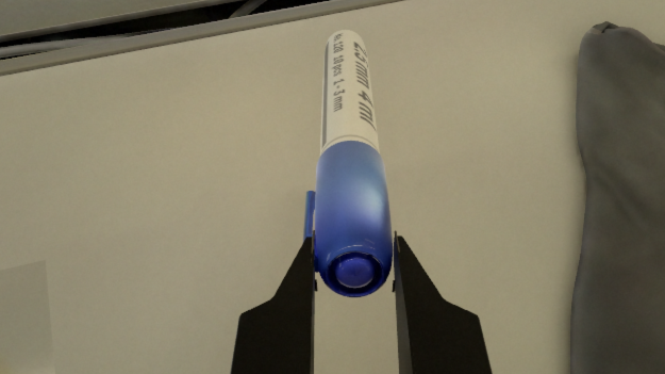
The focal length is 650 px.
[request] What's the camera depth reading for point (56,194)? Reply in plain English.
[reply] Looks like 308 mm.
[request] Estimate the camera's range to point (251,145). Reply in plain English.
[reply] I'd say 325 mm.
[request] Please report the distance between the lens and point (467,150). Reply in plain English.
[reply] Roughly 329 mm from the viewpoint.
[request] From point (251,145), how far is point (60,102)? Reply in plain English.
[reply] Looks like 101 mm.
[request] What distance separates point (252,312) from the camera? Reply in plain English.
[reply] About 115 mm.
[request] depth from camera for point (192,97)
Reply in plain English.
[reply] 337 mm or so.
